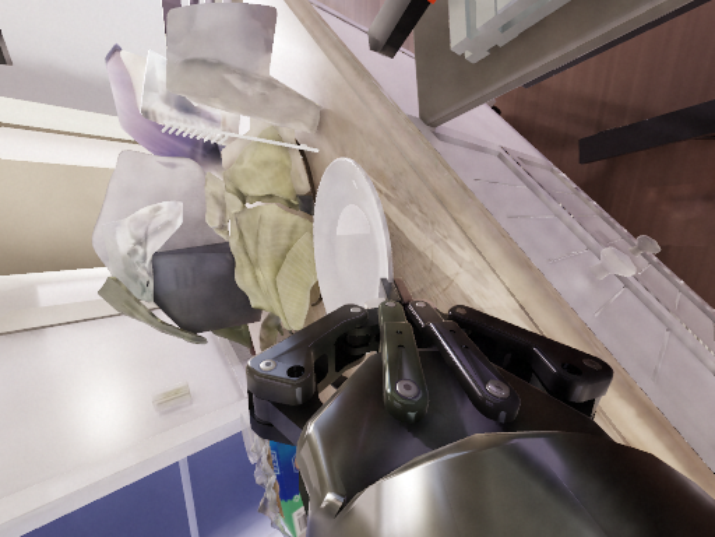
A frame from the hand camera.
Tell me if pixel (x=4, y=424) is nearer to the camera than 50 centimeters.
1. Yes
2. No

2. No

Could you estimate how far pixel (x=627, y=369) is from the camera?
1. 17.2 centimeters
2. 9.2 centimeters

1. 17.2 centimeters

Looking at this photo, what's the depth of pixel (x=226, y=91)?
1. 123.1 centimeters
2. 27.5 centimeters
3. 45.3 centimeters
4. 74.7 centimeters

2. 27.5 centimeters

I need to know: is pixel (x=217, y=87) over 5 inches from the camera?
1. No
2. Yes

2. Yes

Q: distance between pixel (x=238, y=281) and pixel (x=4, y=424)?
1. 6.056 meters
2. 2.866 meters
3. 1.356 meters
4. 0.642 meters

3. 1.356 meters

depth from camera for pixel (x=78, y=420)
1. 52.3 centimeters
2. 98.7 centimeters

2. 98.7 centimeters

